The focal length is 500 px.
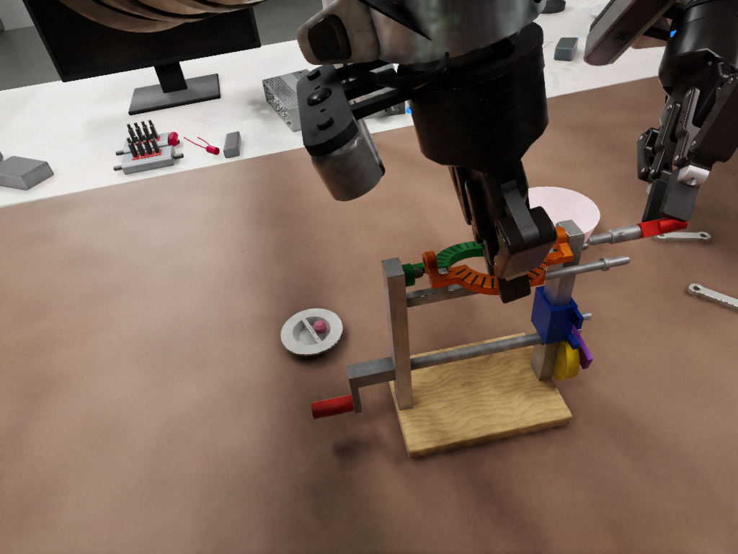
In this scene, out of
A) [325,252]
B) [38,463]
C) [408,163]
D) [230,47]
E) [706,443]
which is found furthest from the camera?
[230,47]

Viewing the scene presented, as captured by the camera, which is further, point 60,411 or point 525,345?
point 60,411

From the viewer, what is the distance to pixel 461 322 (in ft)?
1.965

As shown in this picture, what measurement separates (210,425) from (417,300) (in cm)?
26.9

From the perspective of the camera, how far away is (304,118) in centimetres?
26.0

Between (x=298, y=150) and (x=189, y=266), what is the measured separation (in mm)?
361

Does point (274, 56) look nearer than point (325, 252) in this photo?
No

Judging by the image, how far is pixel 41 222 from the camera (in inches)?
34.06

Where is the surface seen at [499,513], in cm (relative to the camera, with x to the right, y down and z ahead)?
(11.1, 20.2, 43.0)

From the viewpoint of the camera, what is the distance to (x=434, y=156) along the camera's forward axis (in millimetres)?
284

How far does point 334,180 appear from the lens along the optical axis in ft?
0.779

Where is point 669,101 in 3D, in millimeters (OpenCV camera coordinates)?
(270, -158, 452)

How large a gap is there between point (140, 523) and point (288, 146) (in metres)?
0.732

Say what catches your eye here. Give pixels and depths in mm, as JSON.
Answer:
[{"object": "red-handled metal pin", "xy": [641, 231], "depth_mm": 405}, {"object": "light grey round disc", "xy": [292, 334], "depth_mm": 595}, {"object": "crank", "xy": [385, 369], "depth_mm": 459}, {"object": "slider", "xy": [545, 316], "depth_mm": 449}]

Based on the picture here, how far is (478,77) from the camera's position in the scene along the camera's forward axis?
239 mm

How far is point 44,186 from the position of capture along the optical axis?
970 mm

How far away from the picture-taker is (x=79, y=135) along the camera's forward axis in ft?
3.741

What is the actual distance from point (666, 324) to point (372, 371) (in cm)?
35.1
